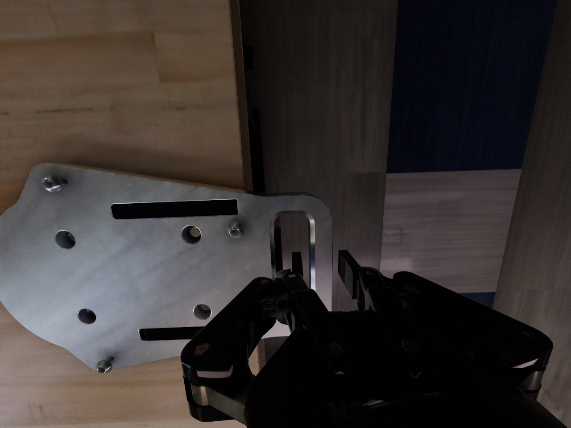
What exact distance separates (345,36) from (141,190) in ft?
3.220

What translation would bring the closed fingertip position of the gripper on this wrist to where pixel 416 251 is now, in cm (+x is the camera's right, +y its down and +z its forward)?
(60.5, 14.0, 80.1)

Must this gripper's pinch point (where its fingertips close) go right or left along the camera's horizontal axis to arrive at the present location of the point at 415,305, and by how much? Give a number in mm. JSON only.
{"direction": "right", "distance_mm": 49}

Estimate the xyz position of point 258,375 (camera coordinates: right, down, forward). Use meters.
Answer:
(-0.009, 0.055, 0.068)

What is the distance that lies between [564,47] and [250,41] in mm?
1242

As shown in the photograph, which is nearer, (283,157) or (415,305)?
(415,305)

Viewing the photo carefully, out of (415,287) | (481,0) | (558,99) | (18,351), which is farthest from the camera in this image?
(558,99)

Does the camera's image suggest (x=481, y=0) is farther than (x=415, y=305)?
Yes

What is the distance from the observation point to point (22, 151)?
16.3 cm

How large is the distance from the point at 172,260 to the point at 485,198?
1.262m

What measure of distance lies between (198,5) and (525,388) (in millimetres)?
267

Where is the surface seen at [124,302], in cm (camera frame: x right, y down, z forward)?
(-13.6, 7.5, 17.0)

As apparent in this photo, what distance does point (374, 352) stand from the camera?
0.073 metres

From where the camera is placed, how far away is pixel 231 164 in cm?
16.7

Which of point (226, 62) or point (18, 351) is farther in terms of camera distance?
point (18, 351)

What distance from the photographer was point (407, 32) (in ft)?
2.555

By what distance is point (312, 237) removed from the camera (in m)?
0.161

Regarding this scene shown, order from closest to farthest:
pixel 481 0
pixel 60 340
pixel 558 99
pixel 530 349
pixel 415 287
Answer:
1. pixel 530 349
2. pixel 415 287
3. pixel 60 340
4. pixel 481 0
5. pixel 558 99

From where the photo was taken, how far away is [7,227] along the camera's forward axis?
15.6cm

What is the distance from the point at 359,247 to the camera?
0.965 metres

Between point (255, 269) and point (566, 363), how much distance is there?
2.015 m

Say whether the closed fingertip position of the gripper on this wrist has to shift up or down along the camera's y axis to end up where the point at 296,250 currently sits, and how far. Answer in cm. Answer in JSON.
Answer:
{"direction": "down", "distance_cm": 13.5}

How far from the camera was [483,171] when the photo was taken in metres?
0.893

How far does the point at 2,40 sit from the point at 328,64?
88.8cm

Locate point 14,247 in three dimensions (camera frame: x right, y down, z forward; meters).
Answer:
(-0.215, 0.026, 0.159)

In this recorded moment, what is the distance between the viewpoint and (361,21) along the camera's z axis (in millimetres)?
771

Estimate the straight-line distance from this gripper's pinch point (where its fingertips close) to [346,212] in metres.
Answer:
0.801
